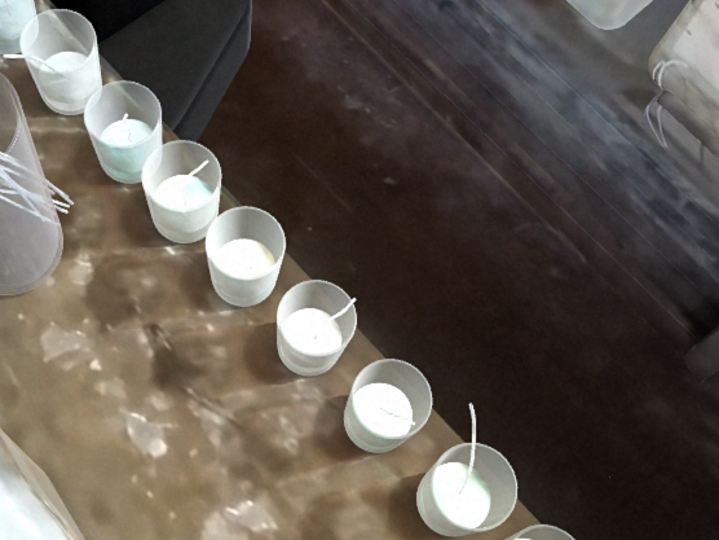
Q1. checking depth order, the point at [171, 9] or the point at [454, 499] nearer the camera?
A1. point at [454, 499]

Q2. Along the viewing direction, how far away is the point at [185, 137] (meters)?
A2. 1.6

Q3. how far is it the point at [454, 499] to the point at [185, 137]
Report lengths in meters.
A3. 1.0

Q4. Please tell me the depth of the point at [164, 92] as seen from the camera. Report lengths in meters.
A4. 1.5

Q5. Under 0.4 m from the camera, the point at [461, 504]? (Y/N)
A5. N

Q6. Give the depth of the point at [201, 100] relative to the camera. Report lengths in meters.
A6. 1.6

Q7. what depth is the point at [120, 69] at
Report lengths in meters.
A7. 1.5

